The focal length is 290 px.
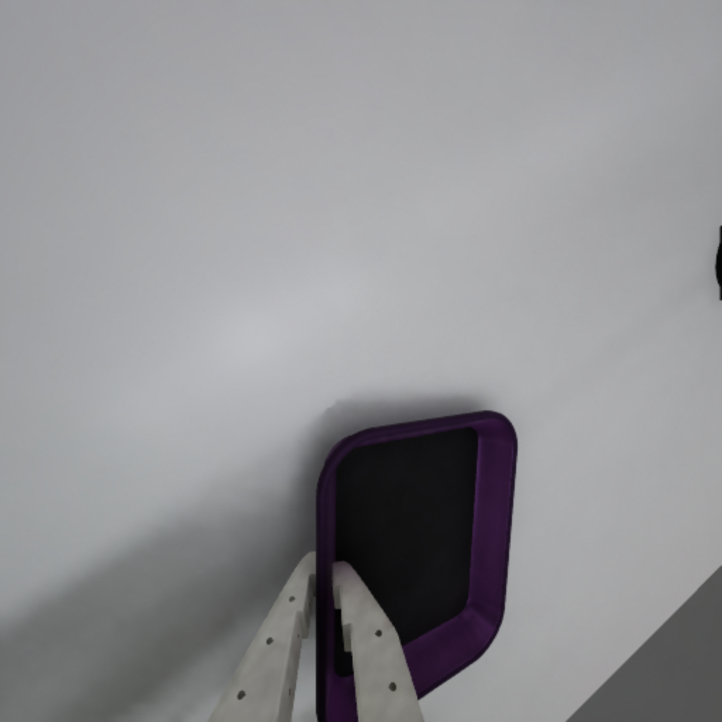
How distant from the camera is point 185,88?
0.243ft

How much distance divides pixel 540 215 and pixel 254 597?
0.192 metres

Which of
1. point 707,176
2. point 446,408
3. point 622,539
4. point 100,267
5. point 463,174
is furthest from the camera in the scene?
point 622,539

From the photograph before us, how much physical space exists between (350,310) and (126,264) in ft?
0.213

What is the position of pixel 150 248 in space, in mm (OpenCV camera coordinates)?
(-58, -31, 79)

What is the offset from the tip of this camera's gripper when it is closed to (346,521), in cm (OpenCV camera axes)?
(-0.5, -1.1, 0.2)

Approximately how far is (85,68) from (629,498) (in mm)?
313

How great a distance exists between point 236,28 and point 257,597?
0.185 metres

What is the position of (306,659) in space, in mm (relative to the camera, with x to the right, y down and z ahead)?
(-24, 135, 130)

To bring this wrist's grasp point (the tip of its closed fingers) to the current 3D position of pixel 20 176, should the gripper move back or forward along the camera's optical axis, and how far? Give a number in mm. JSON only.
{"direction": "back", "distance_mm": 30}

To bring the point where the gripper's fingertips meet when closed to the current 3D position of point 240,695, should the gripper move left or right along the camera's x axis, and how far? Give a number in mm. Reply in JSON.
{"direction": "left", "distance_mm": 27}

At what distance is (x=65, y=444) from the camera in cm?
8.3

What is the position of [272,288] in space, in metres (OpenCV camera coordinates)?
(-0.028, -0.023, 0.091)

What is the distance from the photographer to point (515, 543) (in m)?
0.160

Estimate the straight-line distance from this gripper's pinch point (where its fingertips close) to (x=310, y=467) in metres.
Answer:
0.034

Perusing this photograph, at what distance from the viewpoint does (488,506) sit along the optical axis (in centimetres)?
12.6

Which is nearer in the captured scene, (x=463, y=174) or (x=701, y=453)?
(x=463, y=174)

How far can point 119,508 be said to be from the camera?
91 millimetres

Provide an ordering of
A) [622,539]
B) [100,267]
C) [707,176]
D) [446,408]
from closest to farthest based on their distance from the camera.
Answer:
1. [100,267]
2. [446,408]
3. [707,176]
4. [622,539]

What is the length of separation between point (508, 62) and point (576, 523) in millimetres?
230

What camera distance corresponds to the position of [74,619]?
94mm

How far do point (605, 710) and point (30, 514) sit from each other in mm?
873

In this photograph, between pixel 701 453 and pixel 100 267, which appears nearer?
pixel 100 267

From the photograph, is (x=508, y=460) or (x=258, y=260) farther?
(x=508, y=460)

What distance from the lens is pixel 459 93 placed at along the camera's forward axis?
0.096 metres

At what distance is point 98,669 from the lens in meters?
0.100

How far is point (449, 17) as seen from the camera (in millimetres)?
90
